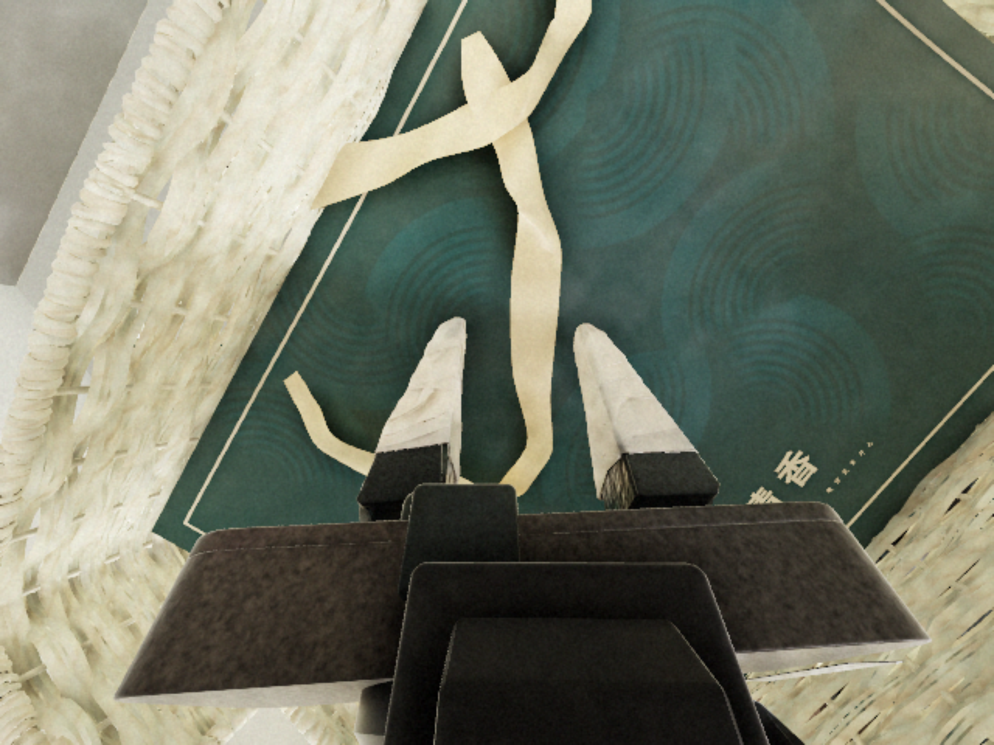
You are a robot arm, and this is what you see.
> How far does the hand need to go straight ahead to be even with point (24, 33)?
228mm
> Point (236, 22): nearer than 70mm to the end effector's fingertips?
no
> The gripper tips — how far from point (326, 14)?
103mm
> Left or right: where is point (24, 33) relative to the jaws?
left
